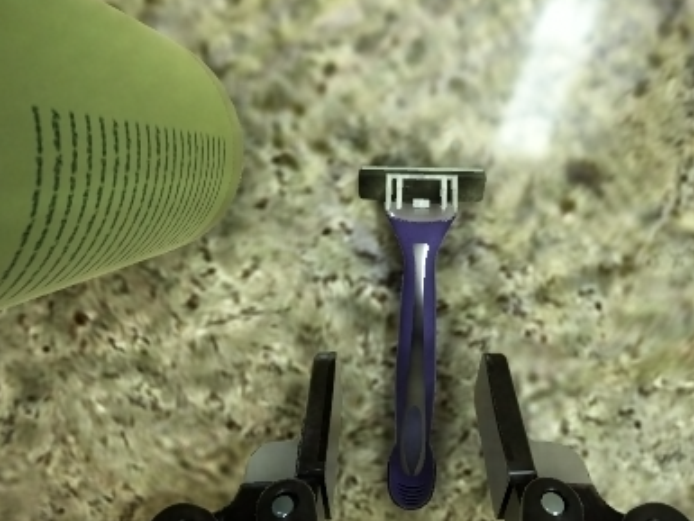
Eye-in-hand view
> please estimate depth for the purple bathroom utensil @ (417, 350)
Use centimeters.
14.3
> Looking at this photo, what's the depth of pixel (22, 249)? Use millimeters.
73
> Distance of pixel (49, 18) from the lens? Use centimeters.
7.6
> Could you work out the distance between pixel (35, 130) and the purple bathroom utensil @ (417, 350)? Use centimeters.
10.8
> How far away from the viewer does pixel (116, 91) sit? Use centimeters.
8.8
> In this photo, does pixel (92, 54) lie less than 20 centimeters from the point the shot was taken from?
Yes.
